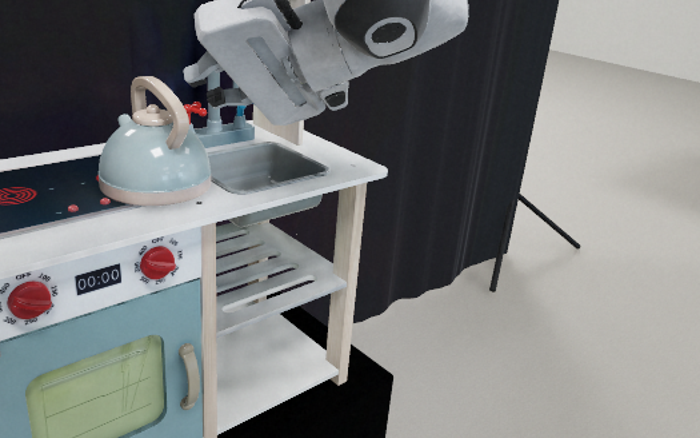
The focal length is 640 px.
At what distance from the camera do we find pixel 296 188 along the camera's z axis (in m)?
0.815

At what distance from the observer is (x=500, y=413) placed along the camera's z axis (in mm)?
1648

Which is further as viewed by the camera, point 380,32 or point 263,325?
point 263,325

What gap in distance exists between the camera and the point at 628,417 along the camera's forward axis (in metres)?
1.676

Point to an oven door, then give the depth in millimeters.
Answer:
[42,386], 690 millimeters

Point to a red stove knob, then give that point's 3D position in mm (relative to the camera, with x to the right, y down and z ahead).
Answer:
[30,302], at (-310, 81, 618)

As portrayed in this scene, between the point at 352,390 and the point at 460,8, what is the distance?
647 mm

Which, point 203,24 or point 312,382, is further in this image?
point 312,382

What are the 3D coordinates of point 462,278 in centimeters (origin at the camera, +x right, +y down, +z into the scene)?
(39.5, 20.9, 225.9)

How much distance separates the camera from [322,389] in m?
1.033

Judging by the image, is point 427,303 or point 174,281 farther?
point 427,303

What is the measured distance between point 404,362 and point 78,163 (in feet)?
3.938

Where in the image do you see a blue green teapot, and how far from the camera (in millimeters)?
(176, 178), 724 millimeters

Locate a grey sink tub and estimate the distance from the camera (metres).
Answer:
(239, 168), 0.938 metres

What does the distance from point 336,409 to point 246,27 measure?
62.9cm

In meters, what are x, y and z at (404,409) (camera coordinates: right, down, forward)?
(0.139, 0.482, 1.632)

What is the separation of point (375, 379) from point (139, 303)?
0.473m

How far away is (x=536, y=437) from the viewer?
158.1cm

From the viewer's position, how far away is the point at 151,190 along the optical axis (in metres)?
0.717

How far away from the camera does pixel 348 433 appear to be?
3.439ft

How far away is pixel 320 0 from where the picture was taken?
64.5 centimetres

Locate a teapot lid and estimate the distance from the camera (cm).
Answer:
(147, 115), 73.0 cm
